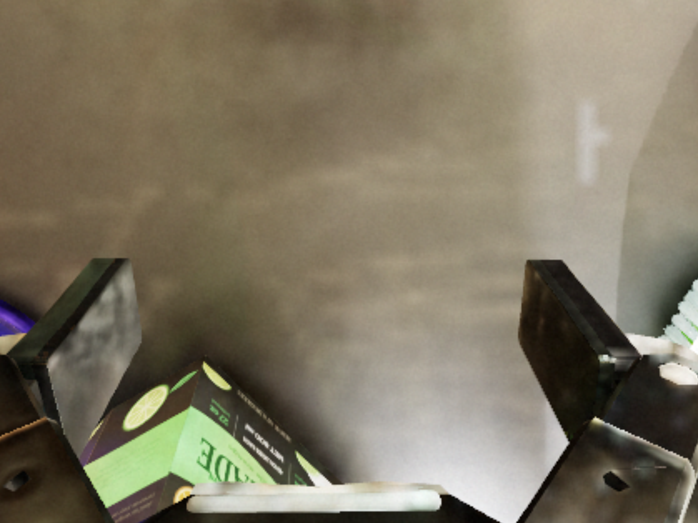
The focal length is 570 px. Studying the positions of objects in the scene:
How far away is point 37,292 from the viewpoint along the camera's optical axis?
24.9 cm

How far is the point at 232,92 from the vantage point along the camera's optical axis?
210 millimetres

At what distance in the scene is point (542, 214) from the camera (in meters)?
0.237

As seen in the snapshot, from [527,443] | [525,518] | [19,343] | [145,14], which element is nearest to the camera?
[525,518]

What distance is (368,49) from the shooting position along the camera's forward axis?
0.669 ft

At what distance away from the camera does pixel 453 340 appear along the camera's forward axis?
0.265 metres

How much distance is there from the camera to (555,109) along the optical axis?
0.709 feet

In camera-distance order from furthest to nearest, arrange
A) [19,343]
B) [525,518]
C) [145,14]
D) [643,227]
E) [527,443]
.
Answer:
1. [527,443]
2. [643,227]
3. [145,14]
4. [19,343]
5. [525,518]

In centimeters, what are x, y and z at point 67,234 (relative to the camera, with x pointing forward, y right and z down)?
(23.6, -11.7, -1.2)

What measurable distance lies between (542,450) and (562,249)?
11.3 cm

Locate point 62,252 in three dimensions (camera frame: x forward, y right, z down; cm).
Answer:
(24.0, -12.1, -0.4)

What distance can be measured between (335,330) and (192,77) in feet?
0.409

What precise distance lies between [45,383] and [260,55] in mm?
148

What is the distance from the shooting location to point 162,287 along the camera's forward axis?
0.817 feet

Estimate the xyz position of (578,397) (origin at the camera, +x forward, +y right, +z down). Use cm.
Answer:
(10.0, 3.9, 2.3)

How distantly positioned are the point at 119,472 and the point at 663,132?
248mm

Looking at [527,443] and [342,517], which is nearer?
[342,517]

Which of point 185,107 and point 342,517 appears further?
point 185,107

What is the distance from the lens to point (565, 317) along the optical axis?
0.341 feet

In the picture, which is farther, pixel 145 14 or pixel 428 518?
pixel 145 14

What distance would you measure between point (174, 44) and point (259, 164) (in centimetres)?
5.4

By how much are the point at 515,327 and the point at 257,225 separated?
0.407 feet

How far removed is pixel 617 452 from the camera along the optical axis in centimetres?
6.5
